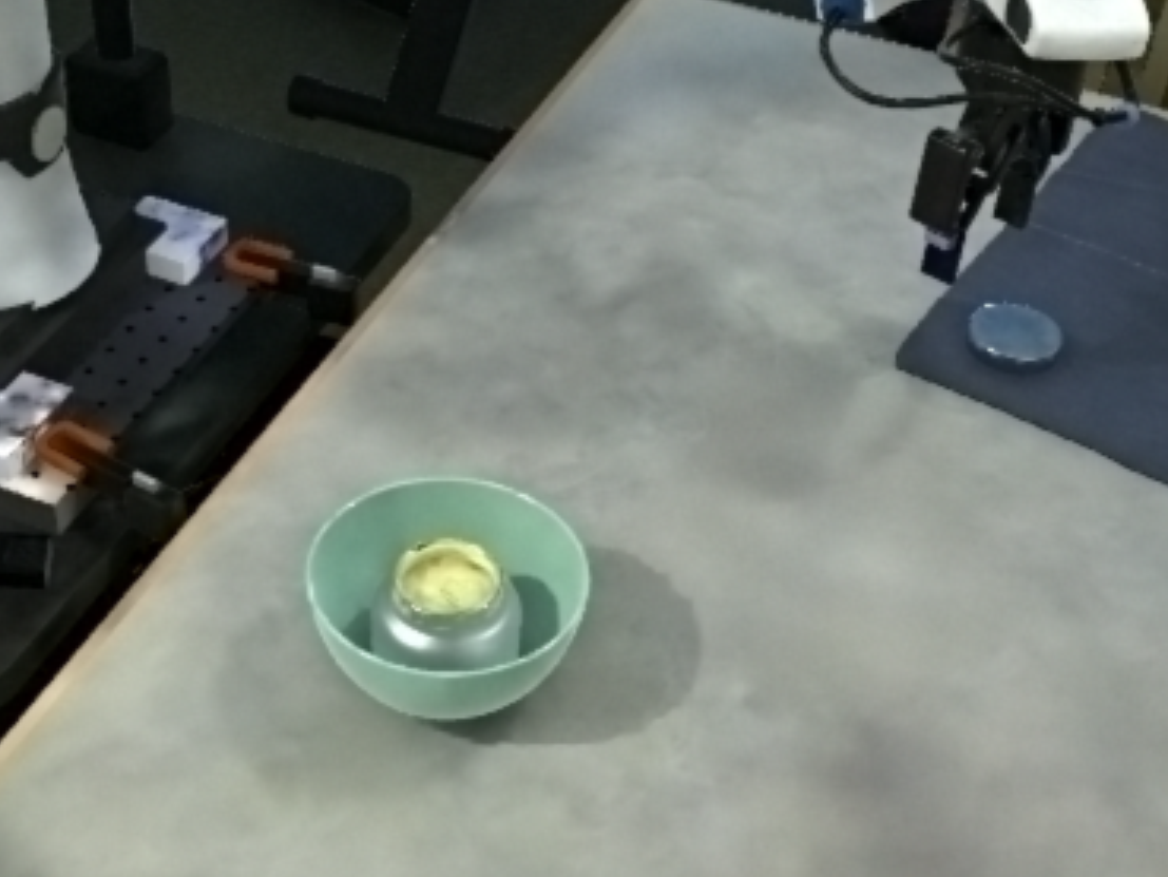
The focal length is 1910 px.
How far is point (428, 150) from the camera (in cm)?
283.9
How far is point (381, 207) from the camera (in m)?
1.433
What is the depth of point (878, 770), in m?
1.029
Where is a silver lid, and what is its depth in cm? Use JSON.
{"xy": [1033, 349], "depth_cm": 127.8}
